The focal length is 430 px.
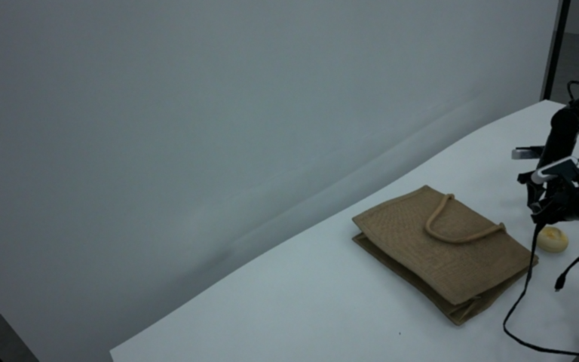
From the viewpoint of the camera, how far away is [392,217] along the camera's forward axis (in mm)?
1140

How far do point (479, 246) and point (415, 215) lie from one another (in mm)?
181

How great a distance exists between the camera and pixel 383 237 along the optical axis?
1.091 meters

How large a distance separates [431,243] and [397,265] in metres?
0.098

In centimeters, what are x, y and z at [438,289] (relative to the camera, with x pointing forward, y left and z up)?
(90.8, -31.3, -22.7)

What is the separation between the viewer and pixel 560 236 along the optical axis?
3.327ft

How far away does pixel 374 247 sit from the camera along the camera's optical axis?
1.117 metres

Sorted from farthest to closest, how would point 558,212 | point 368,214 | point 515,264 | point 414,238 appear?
point 368,214
point 414,238
point 515,264
point 558,212

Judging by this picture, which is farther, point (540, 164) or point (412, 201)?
point (412, 201)

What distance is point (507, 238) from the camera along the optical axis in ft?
3.358

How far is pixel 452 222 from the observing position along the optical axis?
1085 millimetres

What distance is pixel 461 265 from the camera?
96.8cm

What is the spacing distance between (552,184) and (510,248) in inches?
7.75

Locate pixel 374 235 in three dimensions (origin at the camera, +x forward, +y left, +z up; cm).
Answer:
(109.6, -21.5, -13.9)

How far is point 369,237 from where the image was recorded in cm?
109.4

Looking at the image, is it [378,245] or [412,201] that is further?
[412,201]

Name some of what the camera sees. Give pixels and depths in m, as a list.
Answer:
- brown bag (422,237): 1.072 m

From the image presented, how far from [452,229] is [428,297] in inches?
7.80
